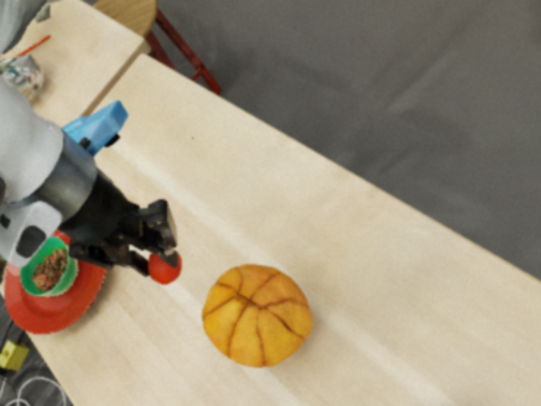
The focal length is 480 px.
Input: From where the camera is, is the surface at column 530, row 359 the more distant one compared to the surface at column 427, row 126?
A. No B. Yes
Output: A
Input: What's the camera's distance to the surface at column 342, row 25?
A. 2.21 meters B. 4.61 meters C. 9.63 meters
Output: A
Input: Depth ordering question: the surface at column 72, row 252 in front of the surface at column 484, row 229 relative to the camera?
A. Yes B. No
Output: A
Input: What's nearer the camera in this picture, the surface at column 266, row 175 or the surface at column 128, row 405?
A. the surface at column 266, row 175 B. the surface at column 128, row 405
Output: B
